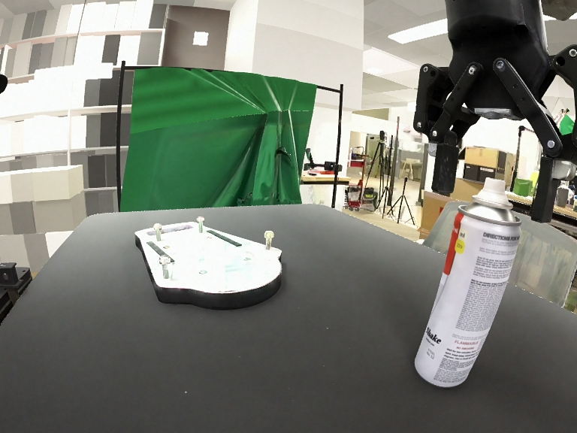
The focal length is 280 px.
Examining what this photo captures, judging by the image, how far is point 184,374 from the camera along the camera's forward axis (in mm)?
187

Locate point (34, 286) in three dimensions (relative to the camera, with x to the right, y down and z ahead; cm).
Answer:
(-33.5, 9.2, 25.7)

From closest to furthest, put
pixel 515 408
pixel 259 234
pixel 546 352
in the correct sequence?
pixel 515 408 < pixel 546 352 < pixel 259 234

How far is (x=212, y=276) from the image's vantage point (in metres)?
0.314

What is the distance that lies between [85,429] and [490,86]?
350 mm

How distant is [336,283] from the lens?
1.190 feet

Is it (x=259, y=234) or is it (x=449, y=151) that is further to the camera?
(x=259, y=234)

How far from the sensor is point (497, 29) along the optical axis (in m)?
0.113

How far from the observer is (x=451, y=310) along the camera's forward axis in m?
0.170

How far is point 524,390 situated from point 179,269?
15.35 inches

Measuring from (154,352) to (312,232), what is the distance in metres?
0.419

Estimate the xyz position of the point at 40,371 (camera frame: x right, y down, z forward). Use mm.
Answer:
(-206, 128, 142)

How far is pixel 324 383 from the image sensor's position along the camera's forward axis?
19.2 cm

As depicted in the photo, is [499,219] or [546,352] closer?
[499,219]

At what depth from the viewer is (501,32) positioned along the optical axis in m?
0.114

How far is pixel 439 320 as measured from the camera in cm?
17.9

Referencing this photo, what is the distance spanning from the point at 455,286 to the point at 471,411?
0.105m

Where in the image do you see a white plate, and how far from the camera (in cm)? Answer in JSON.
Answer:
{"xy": [207, 255], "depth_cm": 37.3}
